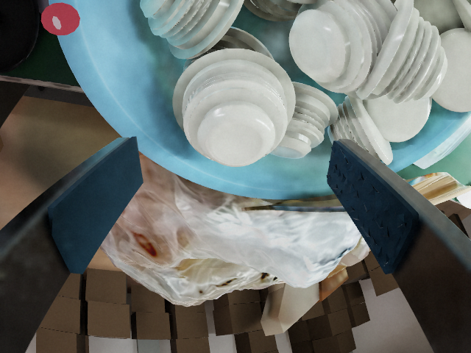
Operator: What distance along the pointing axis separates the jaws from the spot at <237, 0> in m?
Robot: About 0.069 m
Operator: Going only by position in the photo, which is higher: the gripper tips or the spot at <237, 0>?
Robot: The spot at <237, 0>
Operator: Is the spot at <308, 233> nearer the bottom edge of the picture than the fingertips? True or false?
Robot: True
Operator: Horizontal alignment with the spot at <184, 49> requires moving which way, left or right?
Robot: Left
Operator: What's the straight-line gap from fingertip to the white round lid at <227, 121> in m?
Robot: About 0.040 m
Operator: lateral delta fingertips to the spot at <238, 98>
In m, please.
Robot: Right: 0.002 m
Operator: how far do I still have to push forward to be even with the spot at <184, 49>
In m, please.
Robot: About 0.095 m
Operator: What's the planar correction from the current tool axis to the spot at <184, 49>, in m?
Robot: Left: 0.037 m; up: 0.049 m
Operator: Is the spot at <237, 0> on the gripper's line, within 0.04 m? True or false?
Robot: False
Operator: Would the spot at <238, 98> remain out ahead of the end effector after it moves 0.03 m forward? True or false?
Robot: True
